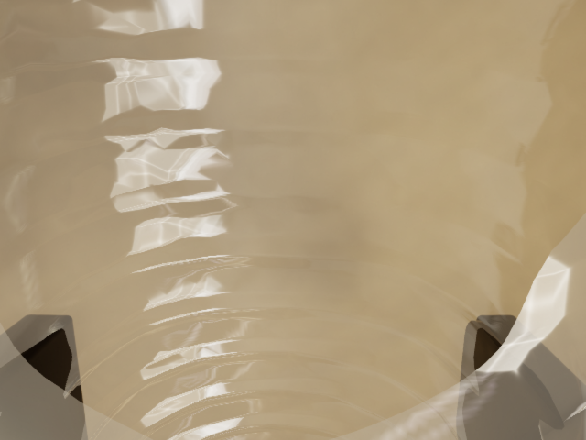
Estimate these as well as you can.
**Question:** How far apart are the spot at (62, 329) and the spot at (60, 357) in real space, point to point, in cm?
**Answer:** 0.4 cm

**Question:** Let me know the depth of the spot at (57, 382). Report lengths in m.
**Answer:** 0.063 m

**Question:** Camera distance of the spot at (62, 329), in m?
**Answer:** 0.064 m

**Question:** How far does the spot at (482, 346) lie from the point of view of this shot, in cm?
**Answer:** 6.4 cm

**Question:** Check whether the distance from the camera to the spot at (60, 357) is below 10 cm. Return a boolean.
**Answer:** true

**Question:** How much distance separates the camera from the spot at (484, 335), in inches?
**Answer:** 2.5 in

